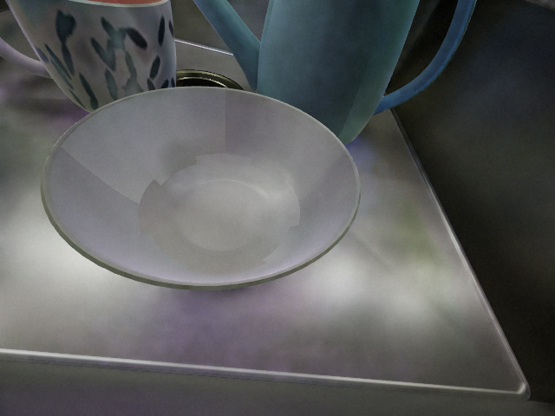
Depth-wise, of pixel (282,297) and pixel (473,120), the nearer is pixel (282,297).
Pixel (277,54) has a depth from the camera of 18.1 cm.
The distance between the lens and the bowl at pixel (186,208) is 15.4 cm.
